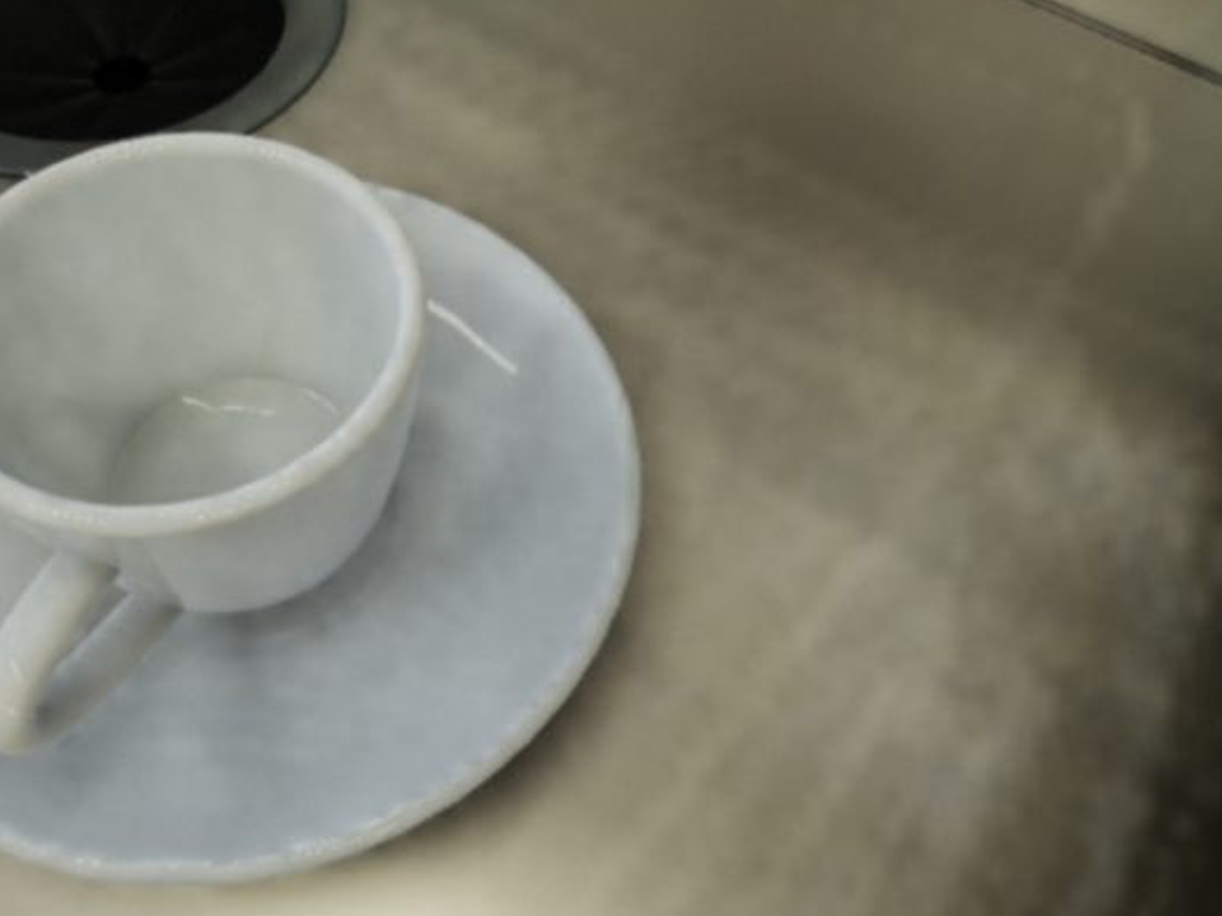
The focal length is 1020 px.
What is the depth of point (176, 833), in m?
0.129
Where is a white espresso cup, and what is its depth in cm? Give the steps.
Position in the image: (117, 311)
Edge pixels: (131, 140), (213, 612)
Size in pixels = √((213 - 131)² + (612 - 140)²) = 479 px
Actual size ≈ 6.6 cm
Distance = focal length × actual size / size in pixels = 1020 × 6.6 / 479 = 14.1 cm
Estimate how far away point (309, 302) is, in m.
0.159
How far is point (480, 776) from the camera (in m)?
0.131
